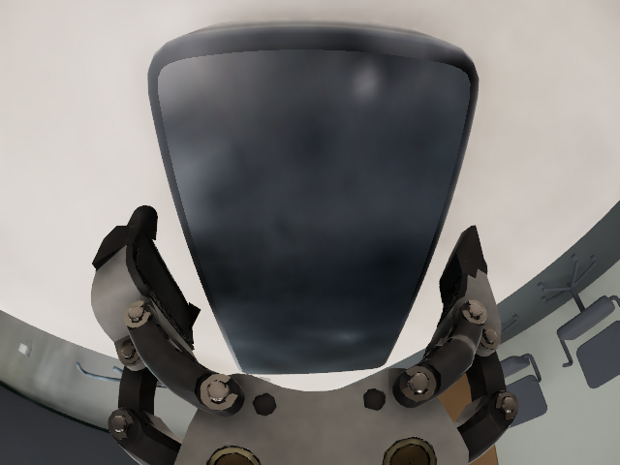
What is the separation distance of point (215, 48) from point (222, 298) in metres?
0.096

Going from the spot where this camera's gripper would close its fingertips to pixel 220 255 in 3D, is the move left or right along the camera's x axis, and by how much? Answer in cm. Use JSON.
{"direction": "left", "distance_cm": 3.2}

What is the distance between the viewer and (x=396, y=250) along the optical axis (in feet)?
0.323

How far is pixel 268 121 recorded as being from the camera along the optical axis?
0.064m

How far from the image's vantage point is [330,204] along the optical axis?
83 mm

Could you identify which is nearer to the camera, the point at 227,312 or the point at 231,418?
the point at 231,418

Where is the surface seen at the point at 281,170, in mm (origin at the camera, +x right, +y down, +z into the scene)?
(-7, -16, 74)

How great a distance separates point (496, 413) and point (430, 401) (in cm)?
2.7

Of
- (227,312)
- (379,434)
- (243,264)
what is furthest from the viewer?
(227,312)

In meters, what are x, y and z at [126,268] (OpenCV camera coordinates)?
(-0.054, 0.011, 0.073)

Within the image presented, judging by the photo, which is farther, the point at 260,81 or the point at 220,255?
the point at 220,255

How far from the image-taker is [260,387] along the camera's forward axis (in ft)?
0.203

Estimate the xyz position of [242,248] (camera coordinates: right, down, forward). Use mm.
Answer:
(-22, 5, 95)

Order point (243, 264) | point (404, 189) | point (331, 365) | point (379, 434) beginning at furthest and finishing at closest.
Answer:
point (331, 365)
point (243, 264)
point (404, 189)
point (379, 434)

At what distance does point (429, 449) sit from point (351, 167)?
0.073 metres

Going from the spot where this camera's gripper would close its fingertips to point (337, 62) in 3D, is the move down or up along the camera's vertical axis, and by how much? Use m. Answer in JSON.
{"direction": "up", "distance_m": 0.030}

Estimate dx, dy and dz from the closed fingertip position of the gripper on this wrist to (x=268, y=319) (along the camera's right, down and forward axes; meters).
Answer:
(-0.020, 0.047, 0.000)

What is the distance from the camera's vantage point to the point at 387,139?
6.8 centimetres

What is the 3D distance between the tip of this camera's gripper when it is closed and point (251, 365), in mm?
117

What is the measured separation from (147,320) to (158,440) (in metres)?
0.033

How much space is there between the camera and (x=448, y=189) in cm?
8.0

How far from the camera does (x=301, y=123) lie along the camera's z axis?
65mm

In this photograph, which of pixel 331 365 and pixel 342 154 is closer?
pixel 342 154

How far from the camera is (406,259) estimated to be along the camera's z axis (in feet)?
0.336

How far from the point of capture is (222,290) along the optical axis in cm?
11.2
